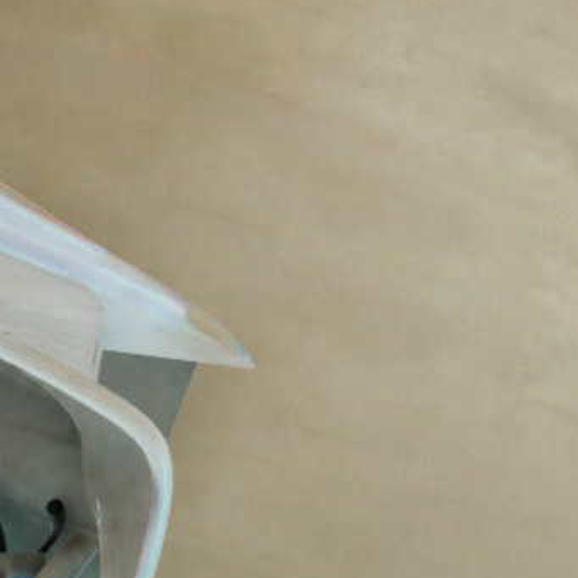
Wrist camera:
Input: Depth order question: does the surface at [195, 377] come after the surface at [24, 250] going away from the camera?
Options: No | Yes
Output: Yes
Input: Depth of the surface at [241, 319] from the viewer?
Options: 130 mm | 260 mm
Output: 260 mm
Input: The surface at [575, 111] vs the surface at [90, 368]: how much deeper into the scene is the first?
Options: 259 mm | 57 mm | 554 mm | 121 mm
Output: 121 mm
